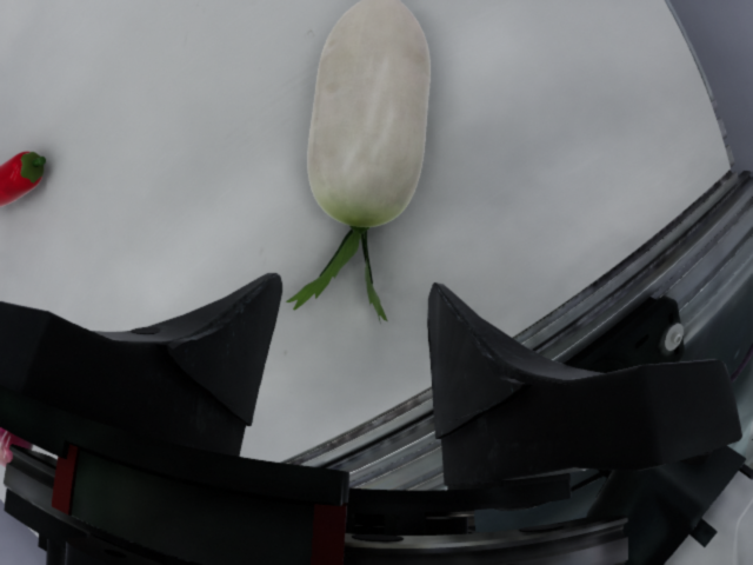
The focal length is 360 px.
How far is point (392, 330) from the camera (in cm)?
23.7
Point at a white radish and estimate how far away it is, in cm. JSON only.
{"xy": [380, 124], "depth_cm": 14.9}
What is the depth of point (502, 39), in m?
0.19
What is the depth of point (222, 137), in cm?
19.8
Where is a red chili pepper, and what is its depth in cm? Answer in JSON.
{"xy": [14, 187], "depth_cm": 16.5}
